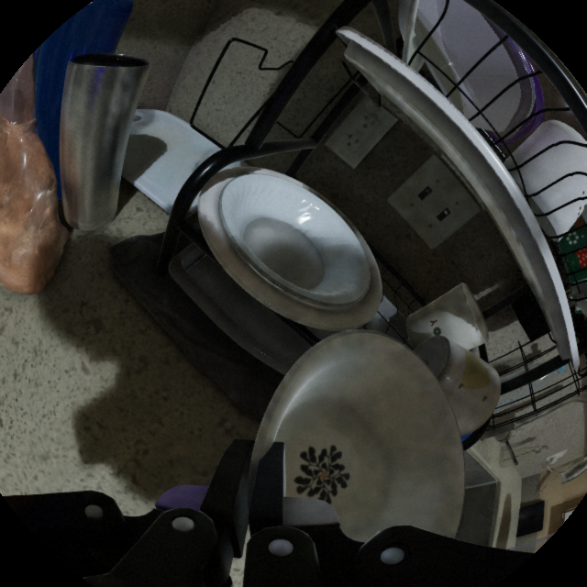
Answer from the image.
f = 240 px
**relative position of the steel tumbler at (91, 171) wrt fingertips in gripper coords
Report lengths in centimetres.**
It needs 18.0 cm to the left, 18.0 cm up and 7.1 cm forward.

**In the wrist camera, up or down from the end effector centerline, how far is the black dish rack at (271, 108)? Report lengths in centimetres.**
A correction of 22.1 cm up.

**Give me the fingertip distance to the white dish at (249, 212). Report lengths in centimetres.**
Around 24.2 cm, I'd say.

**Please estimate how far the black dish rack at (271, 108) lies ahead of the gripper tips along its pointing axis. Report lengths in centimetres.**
Something like 7.8 cm.

